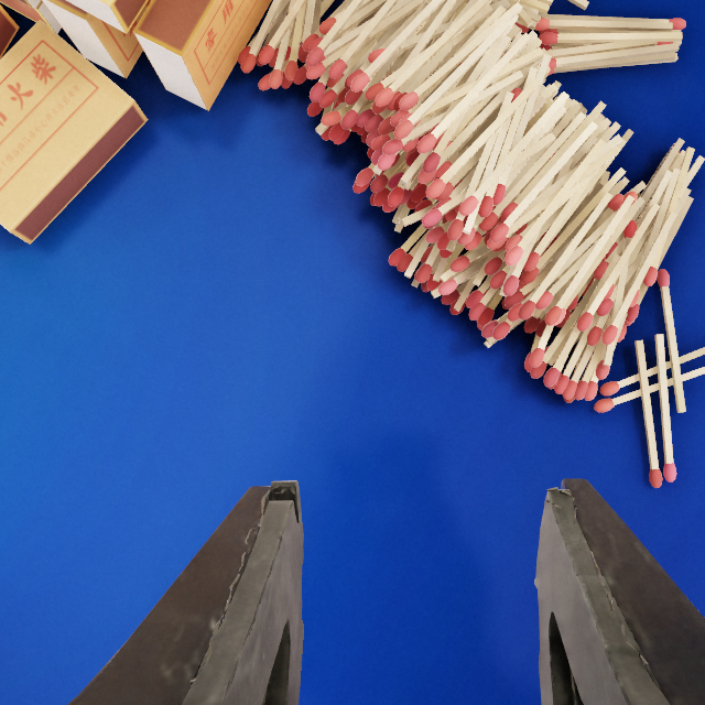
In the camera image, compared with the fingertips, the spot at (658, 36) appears higher.
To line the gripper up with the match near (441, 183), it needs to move 0.6 centimeters right.
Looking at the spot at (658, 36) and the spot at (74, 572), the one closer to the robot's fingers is the spot at (74, 572).
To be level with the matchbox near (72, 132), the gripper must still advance 16.7 centimeters.
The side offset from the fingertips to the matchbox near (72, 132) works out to 9.5 centimeters left.
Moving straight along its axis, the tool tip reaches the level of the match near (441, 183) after 14.1 centimeters.
